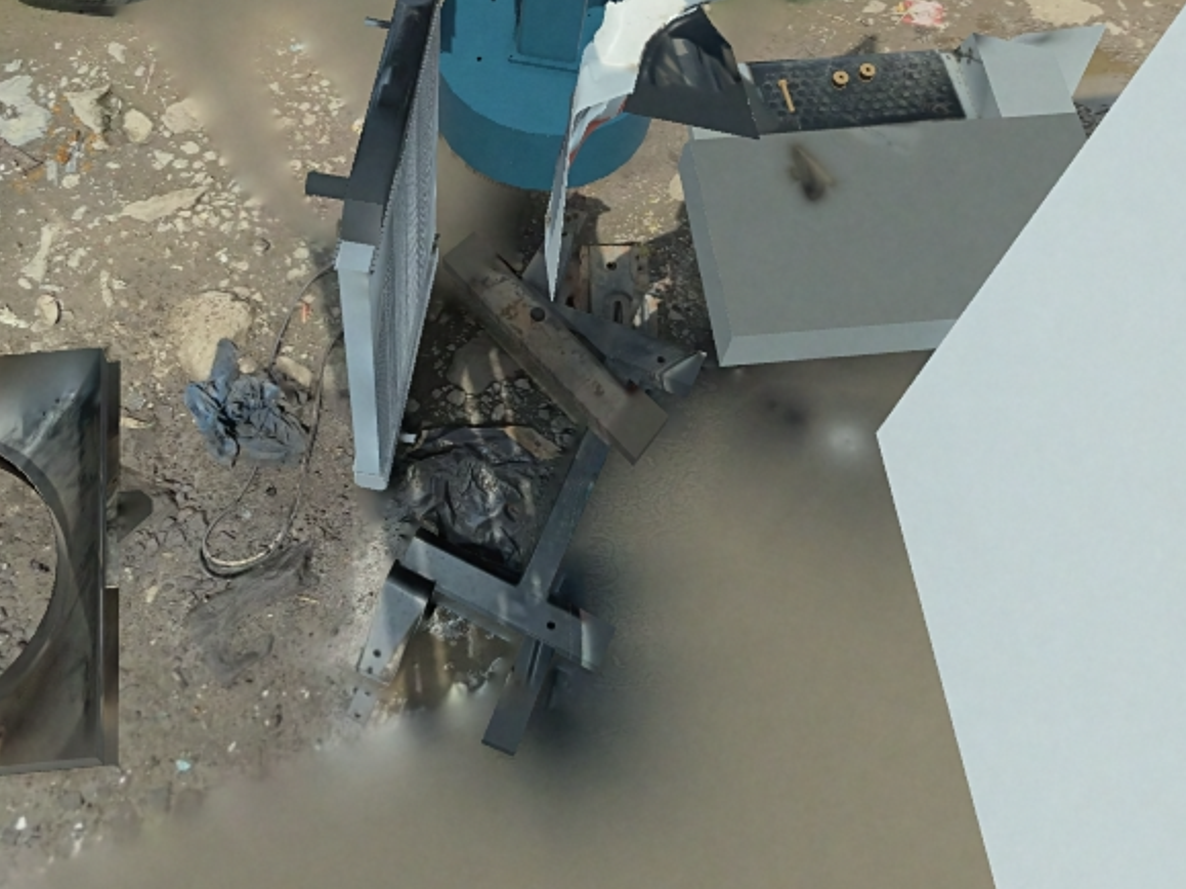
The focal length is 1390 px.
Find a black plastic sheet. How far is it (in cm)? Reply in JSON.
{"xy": [466, 502], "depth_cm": 305.0}
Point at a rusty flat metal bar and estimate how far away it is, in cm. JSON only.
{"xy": [615, 412], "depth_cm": 306.5}
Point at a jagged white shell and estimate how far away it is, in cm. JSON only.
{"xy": [642, 7], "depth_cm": 220.1}
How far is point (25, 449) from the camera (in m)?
3.038
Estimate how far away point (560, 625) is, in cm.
290.3
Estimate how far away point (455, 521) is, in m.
3.031
